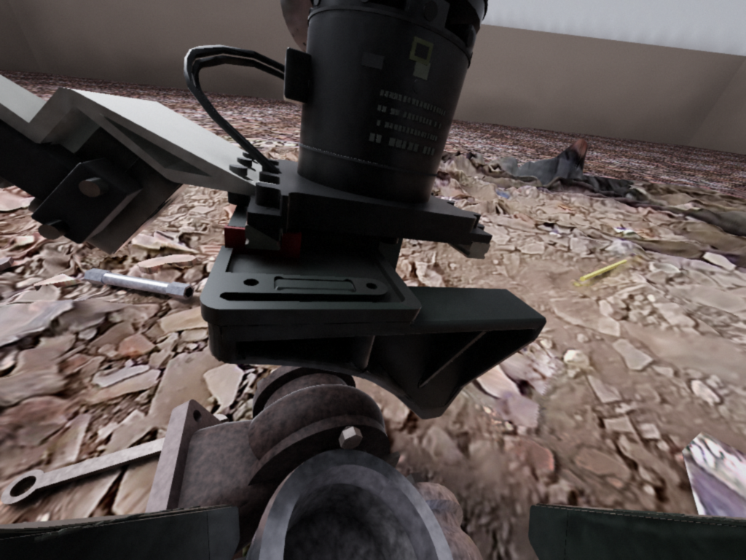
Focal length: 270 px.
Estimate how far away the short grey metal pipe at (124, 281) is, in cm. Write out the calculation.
Real size ≈ 13.2 cm
Edges: (84, 274), (193, 293)
Size in pixels = sqrt((193 - 84)^2 + (293 - 274)^2) = 111 px
Depth = focal length * real size / size in pixels = 270 * 13.2 / 111 = 32.1 cm
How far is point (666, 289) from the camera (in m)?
0.453
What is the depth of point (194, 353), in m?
0.268
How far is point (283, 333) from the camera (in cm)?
6.0
